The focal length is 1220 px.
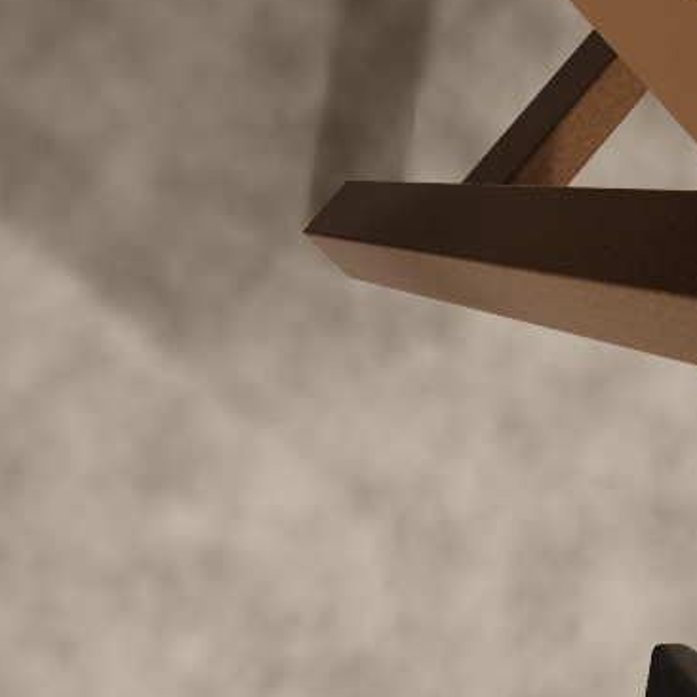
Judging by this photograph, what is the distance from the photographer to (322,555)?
1059 millimetres

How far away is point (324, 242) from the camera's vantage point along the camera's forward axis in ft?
3.201

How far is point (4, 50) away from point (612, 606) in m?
0.741

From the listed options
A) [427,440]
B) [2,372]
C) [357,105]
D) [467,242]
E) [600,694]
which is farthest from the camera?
[600,694]

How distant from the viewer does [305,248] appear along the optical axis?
1.014 m

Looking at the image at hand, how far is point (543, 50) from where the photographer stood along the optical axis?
1062mm

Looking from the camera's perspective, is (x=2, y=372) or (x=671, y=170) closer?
(x=2, y=372)

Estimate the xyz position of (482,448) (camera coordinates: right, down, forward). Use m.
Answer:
(0.120, 0.090, 1.097)

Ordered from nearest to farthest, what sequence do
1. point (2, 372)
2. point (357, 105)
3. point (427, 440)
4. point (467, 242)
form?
point (467, 242) < point (2, 372) < point (357, 105) < point (427, 440)

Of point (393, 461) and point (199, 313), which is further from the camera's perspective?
point (393, 461)

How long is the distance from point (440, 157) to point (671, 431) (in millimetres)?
352

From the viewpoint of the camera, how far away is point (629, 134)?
1.102 metres

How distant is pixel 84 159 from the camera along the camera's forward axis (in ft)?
3.091

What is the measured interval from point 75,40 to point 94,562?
1.370 feet

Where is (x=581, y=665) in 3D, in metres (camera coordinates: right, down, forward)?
(0.221, 0.301, 1.166)

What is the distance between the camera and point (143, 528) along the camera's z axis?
100.0cm

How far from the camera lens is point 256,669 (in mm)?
1052

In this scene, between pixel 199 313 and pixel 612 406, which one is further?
pixel 612 406

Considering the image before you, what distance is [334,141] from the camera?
100.9 cm

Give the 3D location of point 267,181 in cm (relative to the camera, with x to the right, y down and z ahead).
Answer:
(-6.7, -13.7, 99.5)

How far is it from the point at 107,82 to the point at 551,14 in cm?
39.2

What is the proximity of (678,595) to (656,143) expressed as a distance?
0.433m

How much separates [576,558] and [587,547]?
0.015m
